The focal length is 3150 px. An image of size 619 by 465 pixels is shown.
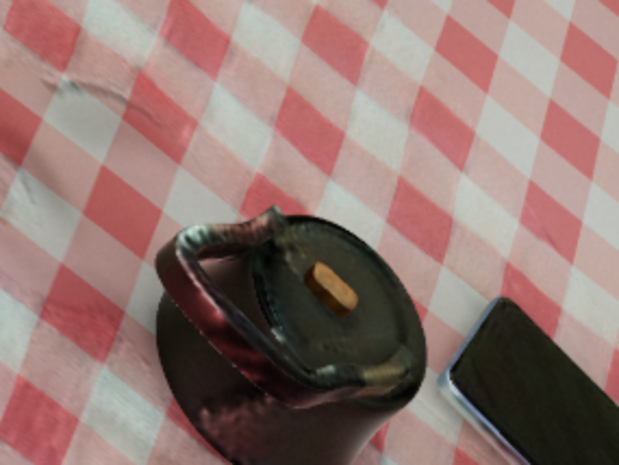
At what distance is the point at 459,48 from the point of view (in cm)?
139.8

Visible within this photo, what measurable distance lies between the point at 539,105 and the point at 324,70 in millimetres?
134

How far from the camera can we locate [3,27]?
1.20m

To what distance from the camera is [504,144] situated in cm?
138.1

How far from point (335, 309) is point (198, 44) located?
17.0 centimetres

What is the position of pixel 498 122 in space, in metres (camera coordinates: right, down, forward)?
(0.083, -0.048, 1.387)

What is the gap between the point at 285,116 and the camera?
1.29 meters

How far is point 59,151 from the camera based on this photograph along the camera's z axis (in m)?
1.19

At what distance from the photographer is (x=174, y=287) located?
1097 millimetres

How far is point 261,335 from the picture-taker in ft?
3.61

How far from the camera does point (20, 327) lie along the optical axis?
3.673ft

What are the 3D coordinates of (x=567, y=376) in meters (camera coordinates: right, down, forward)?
(0.106, 0.059, 1.302)

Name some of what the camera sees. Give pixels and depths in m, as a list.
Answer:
- black bottle lid (294,368): 1.102 m
- black smartphone (520,374): 1.282 m

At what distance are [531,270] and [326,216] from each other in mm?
115
